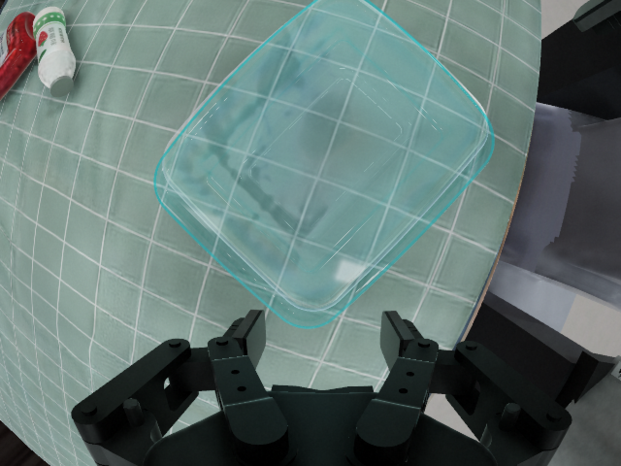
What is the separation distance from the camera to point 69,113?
0.176 m

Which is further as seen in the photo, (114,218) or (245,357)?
(114,218)

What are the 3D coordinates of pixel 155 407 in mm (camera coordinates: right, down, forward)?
(-51, 57, 73)

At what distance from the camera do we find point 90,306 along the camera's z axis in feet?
0.637

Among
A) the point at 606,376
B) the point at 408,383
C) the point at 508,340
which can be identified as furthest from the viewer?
the point at 508,340

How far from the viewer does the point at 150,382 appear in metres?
0.074

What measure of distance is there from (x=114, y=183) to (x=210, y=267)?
0.100 m

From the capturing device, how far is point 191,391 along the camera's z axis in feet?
0.318

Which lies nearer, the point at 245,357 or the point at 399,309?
the point at 245,357

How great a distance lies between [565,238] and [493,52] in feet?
0.874

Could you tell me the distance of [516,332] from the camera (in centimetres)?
29.6

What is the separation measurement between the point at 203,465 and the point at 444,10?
0.278 m

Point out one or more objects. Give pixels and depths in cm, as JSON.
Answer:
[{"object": "small white bottle", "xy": [56, 61], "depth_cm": 14.1}, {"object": "teal food container lid", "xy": [328, 189], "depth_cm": 12.4}]

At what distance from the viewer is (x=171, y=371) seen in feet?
0.280

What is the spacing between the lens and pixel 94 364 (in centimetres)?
20.1

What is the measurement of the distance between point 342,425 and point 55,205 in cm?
27.3

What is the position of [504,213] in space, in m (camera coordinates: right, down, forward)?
(0.138, -0.014, 0.175)

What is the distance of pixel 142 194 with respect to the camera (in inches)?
7.16
